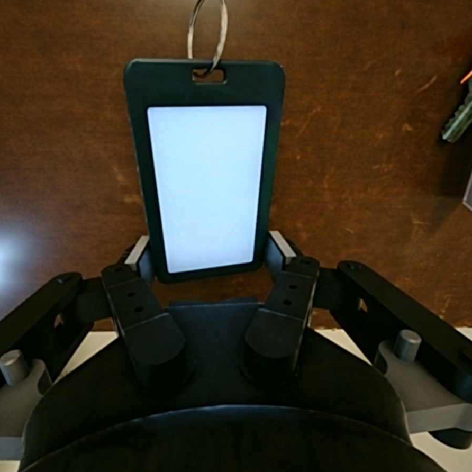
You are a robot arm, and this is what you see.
lateral correction for the orange loop keychain seen at [461, 116]:
Right
Fingers up or down in cam image for the orange loop keychain seen at [461, 116]:
Up
the orange loop keychain seen at [461, 116] forward distance from tips along the tool axis:
0.032 m
